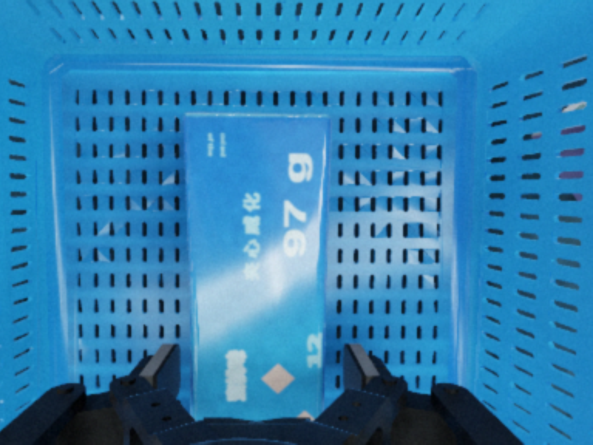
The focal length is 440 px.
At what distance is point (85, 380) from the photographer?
200 mm

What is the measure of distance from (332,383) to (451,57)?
6.24 inches

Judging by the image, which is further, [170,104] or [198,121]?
[170,104]

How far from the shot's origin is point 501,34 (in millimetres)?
178

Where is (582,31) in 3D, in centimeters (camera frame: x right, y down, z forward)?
(9.5, -6.3, 15.1)

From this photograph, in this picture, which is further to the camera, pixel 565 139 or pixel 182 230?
pixel 182 230

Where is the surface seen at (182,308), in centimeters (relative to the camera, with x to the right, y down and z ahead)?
(-5.3, 4.0, 20.0)

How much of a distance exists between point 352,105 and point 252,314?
0.104 metres

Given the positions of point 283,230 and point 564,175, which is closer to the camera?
point 283,230

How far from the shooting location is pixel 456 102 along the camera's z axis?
0.663 feet

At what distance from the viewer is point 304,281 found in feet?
0.521

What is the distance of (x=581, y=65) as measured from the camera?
15.1 cm

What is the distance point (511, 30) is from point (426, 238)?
0.298 ft

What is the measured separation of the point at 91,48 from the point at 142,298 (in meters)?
0.113

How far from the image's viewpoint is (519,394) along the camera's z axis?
0.179m

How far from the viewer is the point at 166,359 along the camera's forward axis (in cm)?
16.6

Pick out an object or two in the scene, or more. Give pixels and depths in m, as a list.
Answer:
- blue basket (51, 260): 0.193 m
- blue cookie box (264, 200): 0.155 m

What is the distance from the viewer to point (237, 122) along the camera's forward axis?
15.3cm
